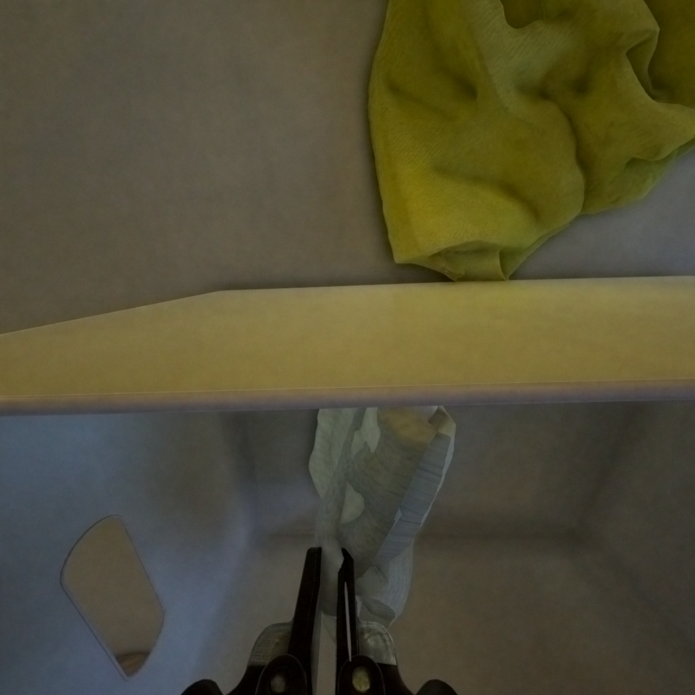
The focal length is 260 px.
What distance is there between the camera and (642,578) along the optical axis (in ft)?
0.739

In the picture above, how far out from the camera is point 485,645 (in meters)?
0.210

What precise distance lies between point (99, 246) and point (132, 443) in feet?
0.453

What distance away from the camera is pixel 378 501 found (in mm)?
95

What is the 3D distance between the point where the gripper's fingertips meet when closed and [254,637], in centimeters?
19.2

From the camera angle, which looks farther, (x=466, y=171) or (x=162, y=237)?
(x=162, y=237)

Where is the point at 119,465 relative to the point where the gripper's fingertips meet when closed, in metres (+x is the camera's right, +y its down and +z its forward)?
(-0.105, -0.038, 0.014)

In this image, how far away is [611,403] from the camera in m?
0.216

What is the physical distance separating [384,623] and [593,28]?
0.293m

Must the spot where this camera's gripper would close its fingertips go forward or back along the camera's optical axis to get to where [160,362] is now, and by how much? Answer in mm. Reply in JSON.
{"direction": "back", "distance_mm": 68}

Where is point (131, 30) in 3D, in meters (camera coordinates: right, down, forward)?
(-0.115, -0.168, 0.137)

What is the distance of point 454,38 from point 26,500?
25.2 centimetres

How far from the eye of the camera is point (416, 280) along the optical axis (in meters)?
0.182

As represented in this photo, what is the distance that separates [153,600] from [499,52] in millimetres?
579

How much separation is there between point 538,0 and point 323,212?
13.3 cm

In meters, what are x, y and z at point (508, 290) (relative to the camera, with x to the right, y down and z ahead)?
(0.076, -0.027, 0.122)

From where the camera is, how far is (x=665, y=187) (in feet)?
0.529

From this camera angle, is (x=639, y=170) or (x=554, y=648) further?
(x=554, y=648)

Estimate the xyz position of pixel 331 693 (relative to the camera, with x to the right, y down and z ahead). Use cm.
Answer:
(-1.2, 25.2, 18.8)

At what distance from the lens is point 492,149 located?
5.40 inches

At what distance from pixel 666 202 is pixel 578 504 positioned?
0.268m

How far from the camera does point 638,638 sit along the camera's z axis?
21.1 centimetres

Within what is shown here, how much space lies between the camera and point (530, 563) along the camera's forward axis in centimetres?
26.2

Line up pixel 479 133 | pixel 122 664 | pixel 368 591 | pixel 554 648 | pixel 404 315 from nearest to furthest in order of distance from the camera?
pixel 404 315
pixel 368 591
pixel 479 133
pixel 554 648
pixel 122 664

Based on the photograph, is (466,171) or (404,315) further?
(466,171)

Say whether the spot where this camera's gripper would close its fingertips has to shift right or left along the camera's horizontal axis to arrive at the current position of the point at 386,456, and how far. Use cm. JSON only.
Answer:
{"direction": "right", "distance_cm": 2.1}

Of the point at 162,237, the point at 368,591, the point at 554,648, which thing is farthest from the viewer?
the point at 554,648
